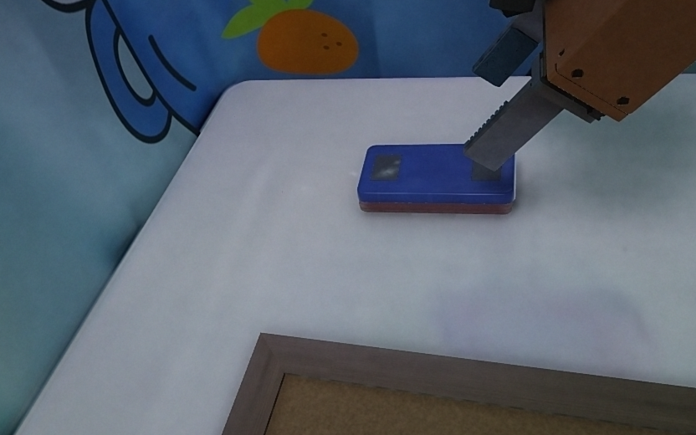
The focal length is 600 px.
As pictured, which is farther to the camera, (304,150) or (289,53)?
(289,53)

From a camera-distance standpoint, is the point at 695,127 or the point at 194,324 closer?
the point at 194,324

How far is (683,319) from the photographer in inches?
13.93

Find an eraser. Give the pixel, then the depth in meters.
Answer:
(391, 178), 0.444 meters

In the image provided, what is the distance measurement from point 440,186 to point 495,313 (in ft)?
0.329

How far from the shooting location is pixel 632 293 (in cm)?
37.1

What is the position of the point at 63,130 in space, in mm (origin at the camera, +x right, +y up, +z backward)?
(-189, 58, -393)

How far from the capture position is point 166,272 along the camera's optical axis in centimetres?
45.4

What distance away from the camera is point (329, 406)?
0.343 m

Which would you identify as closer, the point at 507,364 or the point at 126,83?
the point at 507,364

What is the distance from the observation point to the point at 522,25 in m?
0.394

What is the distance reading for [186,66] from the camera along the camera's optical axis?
56.5 cm

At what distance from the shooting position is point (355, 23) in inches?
23.13

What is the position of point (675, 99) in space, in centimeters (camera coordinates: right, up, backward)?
(25.7, 9.3, -48.1)

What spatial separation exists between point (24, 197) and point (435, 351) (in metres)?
0.272

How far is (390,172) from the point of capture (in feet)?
1.472

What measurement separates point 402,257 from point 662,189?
18.5 cm

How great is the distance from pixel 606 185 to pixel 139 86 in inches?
14.66
